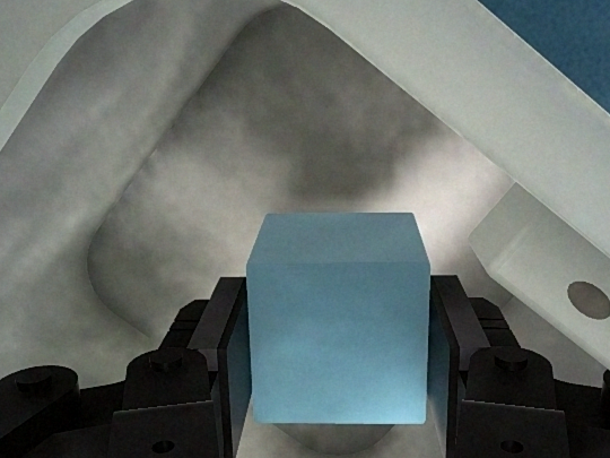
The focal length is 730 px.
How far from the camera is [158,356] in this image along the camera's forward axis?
0.360 feet

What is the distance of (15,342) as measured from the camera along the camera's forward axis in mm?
200

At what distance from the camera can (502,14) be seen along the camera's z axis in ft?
0.74

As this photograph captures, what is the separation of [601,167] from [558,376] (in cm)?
14.4

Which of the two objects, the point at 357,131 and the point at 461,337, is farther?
the point at 357,131

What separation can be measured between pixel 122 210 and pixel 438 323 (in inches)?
5.80

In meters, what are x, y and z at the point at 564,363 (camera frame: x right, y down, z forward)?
(0.072, 0.037, 0.200)

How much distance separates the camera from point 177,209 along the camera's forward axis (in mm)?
245

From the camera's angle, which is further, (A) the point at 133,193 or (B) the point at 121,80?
(A) the point at 133,193

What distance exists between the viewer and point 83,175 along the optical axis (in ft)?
0.56

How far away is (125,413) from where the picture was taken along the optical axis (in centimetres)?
8.8

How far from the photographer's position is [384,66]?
0.223 ft

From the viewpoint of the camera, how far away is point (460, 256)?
0.25 m

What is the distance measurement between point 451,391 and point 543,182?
0.187 ft

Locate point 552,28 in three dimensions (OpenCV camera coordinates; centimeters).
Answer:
(7.8, -6.3, 22.8)

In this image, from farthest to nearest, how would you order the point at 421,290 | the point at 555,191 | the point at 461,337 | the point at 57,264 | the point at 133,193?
the point at 133,193 → the point at 57,264 → the point at 421,290 → the point at 461,337 → the point at 555,191

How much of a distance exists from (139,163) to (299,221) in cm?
8.9

